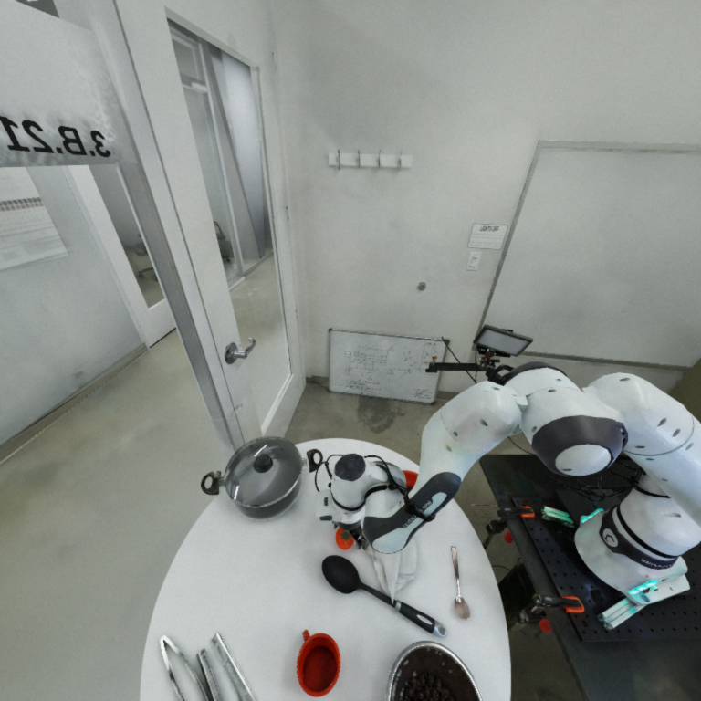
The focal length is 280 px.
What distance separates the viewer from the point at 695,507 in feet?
1.510

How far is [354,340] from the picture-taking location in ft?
7.111

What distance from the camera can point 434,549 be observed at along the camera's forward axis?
33.17 inches

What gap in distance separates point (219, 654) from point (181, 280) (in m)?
0.962

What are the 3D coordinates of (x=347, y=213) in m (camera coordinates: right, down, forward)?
(-0.019, -0.818, 1.683)

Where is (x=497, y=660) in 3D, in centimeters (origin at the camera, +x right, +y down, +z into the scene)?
(34.3, 72.2, 65.8)

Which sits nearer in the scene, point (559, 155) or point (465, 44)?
point (465, 44)

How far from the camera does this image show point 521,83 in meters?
1.276

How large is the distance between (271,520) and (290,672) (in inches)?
13.36

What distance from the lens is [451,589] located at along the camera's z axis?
765mm

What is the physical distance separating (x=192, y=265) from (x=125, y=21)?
527mm

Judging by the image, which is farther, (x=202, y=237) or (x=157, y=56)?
(x=202, y=237)

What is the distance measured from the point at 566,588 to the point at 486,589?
192 mm

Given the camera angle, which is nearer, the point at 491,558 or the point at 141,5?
the point at 141,5

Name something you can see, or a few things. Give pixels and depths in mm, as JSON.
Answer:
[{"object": "black pot", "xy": [268, 511], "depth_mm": 851}, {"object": "glass lid", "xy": [273, 457], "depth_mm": 933}, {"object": "silver bowl", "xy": [458, 677], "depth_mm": 603}, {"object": "black serving spoon", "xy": [343, 578], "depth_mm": 777}, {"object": "whiteboard", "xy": [362, 365], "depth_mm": 2261}, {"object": "red mug", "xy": [309, 663], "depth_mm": 646}]

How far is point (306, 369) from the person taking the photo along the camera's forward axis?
2420 mm

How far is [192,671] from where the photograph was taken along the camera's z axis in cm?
62.1

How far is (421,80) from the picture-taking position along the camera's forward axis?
4.325ft
